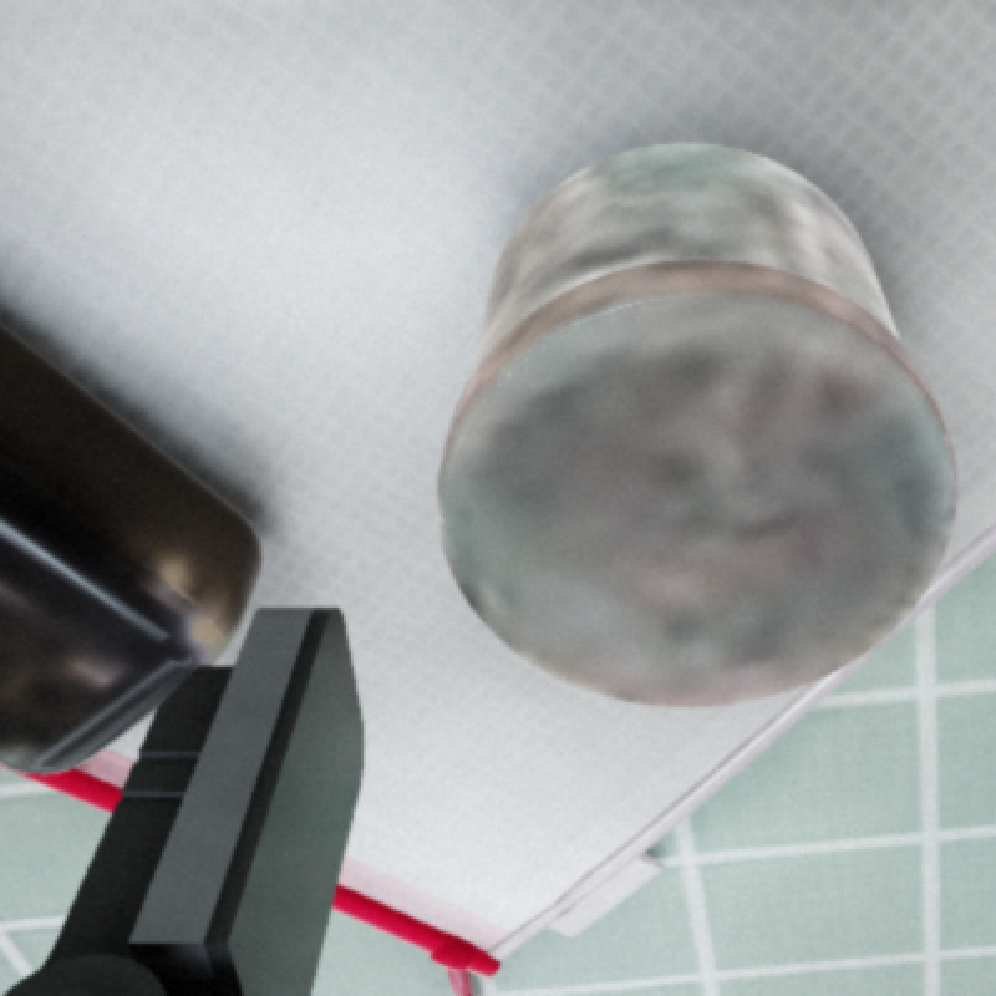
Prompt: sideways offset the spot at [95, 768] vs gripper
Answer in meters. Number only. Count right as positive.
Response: -0.110

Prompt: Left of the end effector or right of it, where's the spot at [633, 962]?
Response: left

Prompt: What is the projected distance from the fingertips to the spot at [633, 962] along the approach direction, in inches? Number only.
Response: 2.7

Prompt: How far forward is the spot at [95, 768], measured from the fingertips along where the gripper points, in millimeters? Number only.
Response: 66

